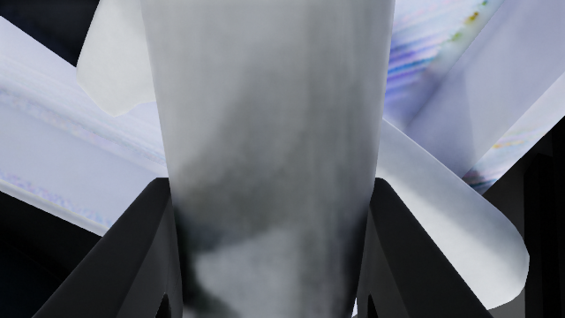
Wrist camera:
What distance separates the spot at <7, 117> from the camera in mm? About 254 millimetres.
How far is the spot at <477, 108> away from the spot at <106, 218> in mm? About 144 millimetres.
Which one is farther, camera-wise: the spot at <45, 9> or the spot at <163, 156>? The spot at <163, 156>.
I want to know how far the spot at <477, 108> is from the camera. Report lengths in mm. About 186 millimetres.
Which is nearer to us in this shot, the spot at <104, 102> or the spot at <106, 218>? The spot at <104, 102>.
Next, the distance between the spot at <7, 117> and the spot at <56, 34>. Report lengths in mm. About 84 millimetres.
